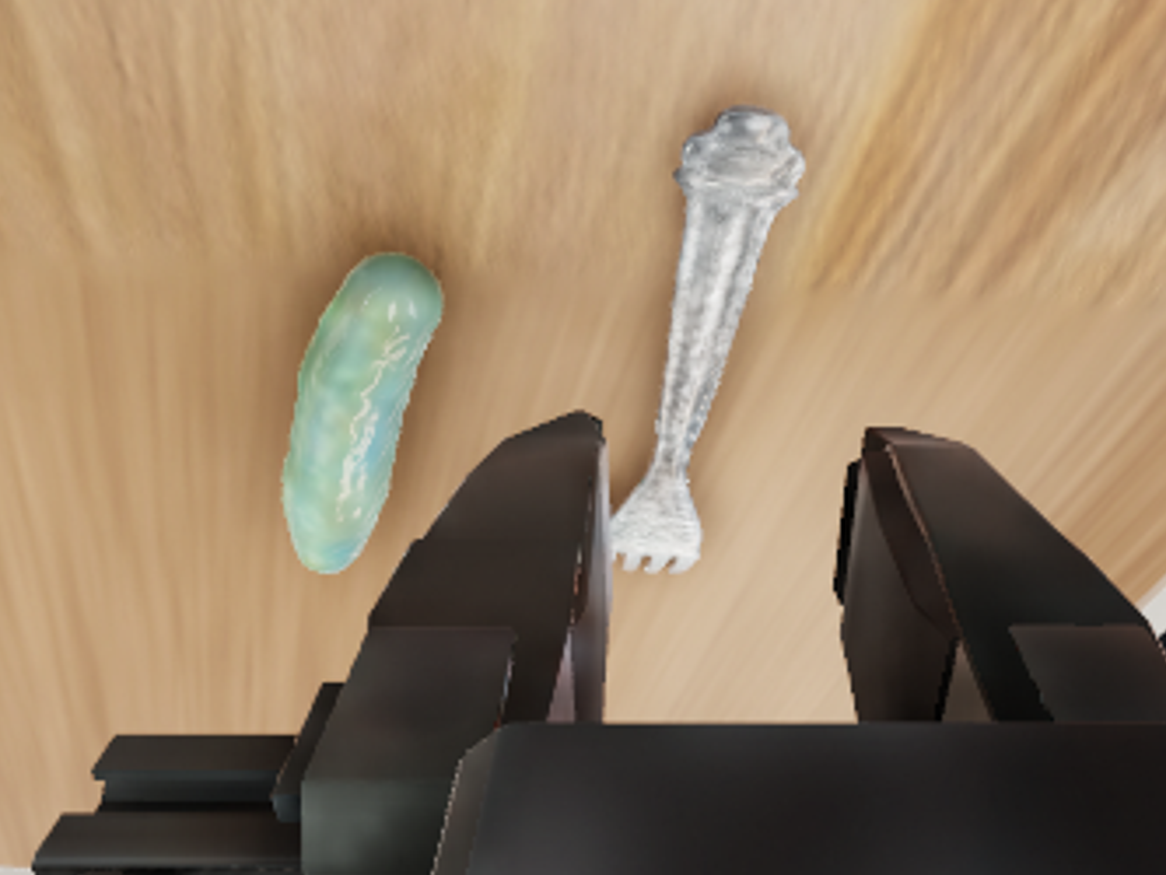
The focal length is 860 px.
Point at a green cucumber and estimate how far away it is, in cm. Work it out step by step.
Pixel: (330, 425)
Edges: (298, 394), (402, 425)
Size in the image = sqrt((402 - 298)^2 + (425 - 394)^2) = 109 px
Real size: about 1.8 cm
Distance = focal length * real size / size in the image = 860 * 1.8 / 109 = 14.2 cm
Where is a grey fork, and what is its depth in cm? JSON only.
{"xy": [723, 197], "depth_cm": 13.8}
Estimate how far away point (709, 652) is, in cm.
22.3
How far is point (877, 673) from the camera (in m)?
0.078
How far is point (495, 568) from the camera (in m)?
0.070
